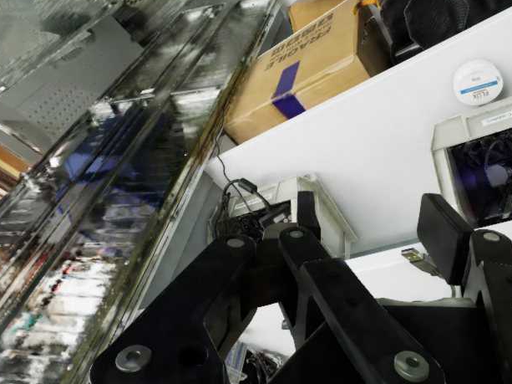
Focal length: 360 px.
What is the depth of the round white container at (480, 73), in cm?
50.4
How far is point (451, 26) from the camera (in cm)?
63.3
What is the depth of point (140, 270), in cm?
52.7
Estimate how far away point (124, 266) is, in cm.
51.4
